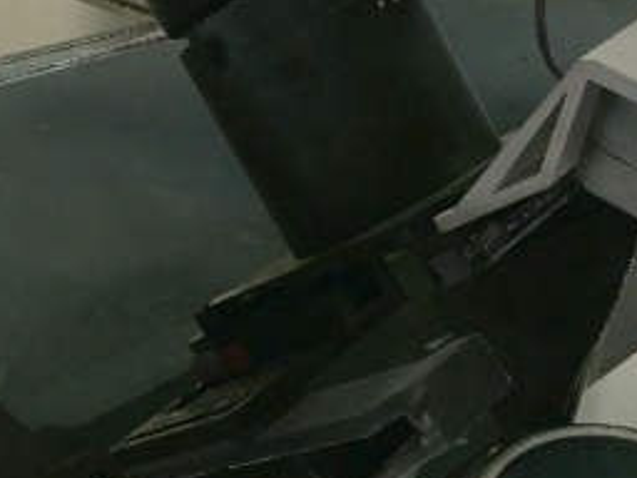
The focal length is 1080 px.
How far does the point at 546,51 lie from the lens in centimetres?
64.3

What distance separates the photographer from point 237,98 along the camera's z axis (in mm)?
241

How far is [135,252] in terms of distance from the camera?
1.915ft

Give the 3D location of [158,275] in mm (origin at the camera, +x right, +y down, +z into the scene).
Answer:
(-79, 19, 562)

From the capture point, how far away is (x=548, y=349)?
31.1cm

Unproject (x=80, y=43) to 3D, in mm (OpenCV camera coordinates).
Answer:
(-181, -152, 886)

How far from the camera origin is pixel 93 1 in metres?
1.071

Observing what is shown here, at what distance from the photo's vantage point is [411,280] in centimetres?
54.2

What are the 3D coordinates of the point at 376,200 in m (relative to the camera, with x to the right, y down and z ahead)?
(0.013, -0.008, 0.235)

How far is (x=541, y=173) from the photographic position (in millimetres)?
191

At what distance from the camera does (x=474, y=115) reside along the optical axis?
24.6cm

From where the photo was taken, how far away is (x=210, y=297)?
0.541 m
